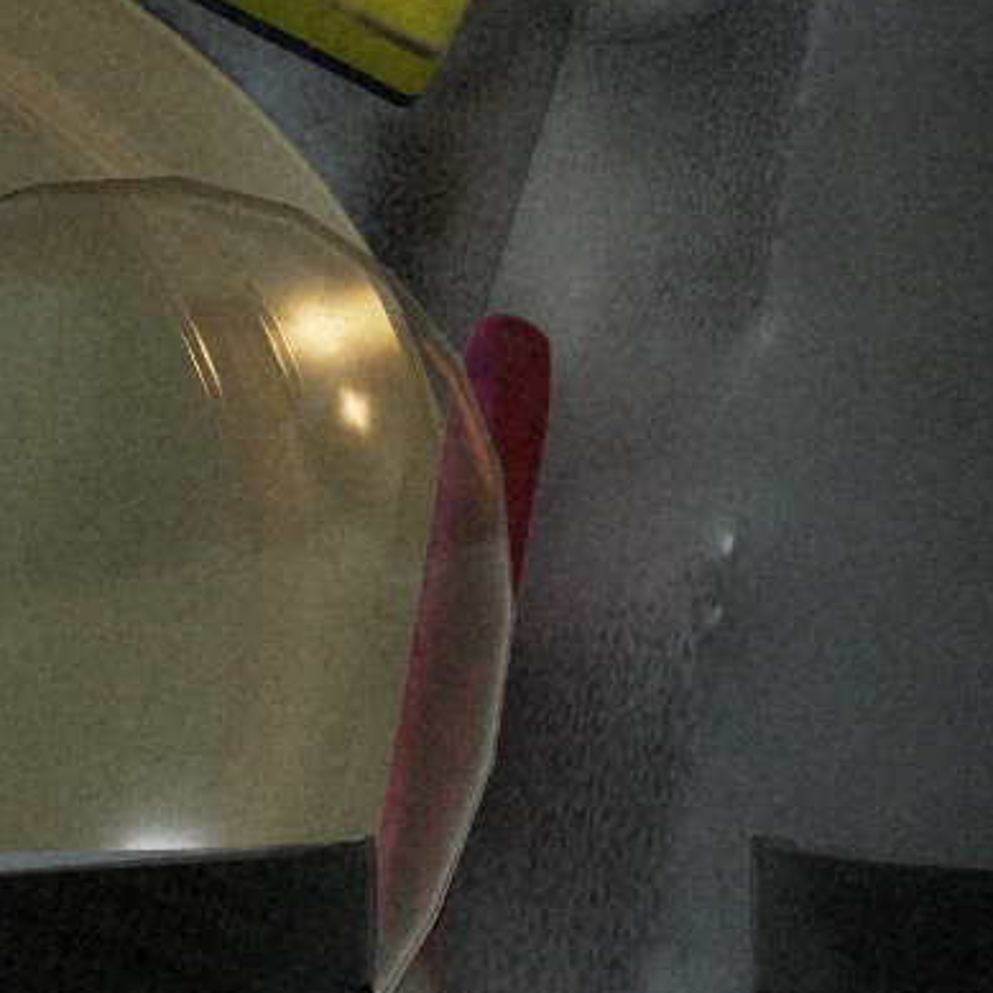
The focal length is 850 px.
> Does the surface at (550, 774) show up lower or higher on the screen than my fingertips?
Higher.
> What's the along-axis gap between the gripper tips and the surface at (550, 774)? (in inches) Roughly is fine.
3 in.
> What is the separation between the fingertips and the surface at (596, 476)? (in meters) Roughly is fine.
0.09 m.
